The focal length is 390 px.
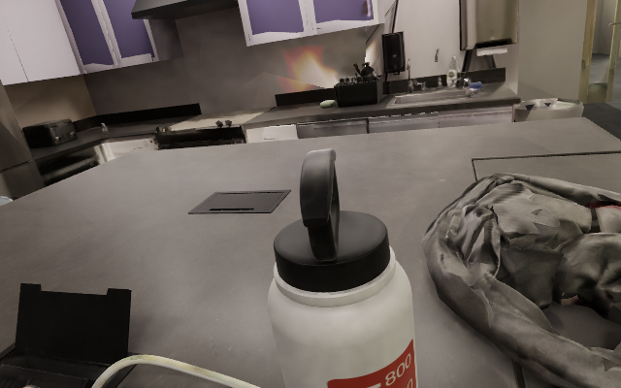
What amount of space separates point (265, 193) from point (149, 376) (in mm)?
579

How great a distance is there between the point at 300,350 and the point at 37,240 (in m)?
0.977

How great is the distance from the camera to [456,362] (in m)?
0.418

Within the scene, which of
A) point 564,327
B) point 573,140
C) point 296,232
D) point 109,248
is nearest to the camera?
point 296,232

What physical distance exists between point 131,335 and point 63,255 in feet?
1.327

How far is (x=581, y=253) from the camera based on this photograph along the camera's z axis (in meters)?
0.456

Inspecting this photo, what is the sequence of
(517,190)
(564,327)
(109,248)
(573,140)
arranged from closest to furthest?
(564,327), (517,190), (109,248), (573,140)

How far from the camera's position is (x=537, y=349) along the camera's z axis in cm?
37.9

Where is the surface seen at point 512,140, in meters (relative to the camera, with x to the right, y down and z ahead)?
(0.577, -0.154, 1.108)

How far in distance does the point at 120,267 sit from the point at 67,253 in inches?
7.44

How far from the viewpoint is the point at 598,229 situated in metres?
0.551

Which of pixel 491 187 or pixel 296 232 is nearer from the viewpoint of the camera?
pixel 296 232

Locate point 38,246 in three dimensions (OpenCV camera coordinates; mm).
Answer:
(-630, 122, 898)

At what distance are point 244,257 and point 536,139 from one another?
0.883m

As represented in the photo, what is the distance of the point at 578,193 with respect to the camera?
0.565m

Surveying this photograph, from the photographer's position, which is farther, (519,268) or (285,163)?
(285,163)

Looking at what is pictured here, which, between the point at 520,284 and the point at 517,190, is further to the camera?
the point at 517,190

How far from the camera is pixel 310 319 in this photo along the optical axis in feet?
0.684

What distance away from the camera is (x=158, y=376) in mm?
464

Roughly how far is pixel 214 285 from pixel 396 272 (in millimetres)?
462

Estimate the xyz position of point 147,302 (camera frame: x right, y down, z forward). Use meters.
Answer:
(-0.260, 0.172, 0.616)

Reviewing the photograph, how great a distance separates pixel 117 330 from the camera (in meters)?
0.503

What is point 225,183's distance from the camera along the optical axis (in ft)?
3.711
